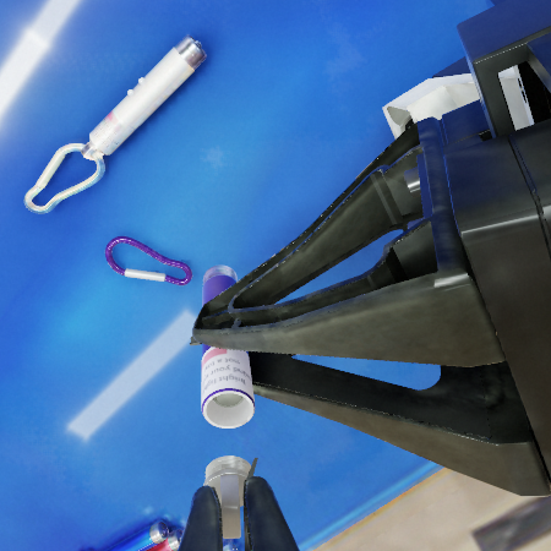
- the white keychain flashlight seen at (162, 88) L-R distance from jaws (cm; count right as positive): -2.3
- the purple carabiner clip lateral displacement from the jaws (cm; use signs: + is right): -2.5
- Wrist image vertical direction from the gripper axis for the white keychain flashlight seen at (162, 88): up
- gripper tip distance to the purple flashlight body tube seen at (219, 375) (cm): 3.0
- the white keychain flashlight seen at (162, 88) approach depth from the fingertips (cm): 15.2
